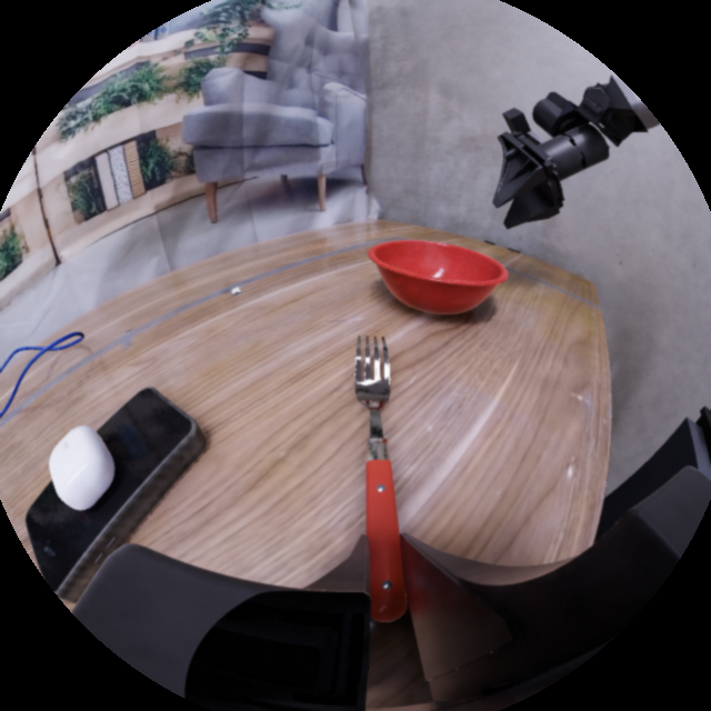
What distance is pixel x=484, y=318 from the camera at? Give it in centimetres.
Approximately 27.7 centimetres.

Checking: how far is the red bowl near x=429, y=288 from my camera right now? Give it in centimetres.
23.1 centimetres, roughly.

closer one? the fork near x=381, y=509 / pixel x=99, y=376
Pretty sure it's the fork near x=381, y=509.

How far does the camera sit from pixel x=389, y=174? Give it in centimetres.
Maybe 74.9 centimetres.

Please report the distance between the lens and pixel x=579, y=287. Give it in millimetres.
Somewhere near 410 millimetres.

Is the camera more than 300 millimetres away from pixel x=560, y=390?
no

